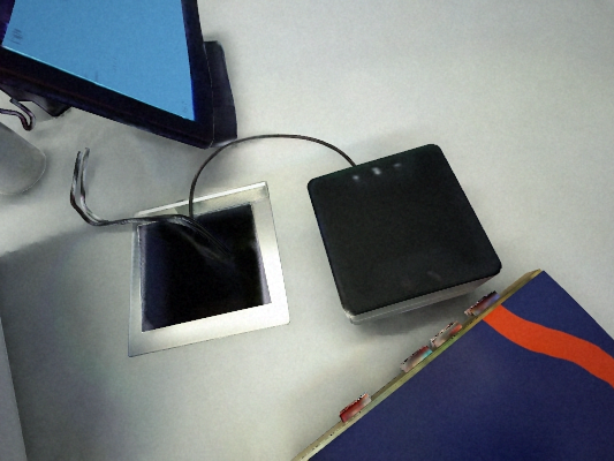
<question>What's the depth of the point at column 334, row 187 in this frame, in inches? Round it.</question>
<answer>10 inches.</answer>
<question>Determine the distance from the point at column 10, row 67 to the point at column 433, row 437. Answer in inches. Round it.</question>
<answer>15 inches.</answer>
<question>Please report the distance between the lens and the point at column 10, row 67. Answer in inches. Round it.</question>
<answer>8 inches.</answer>
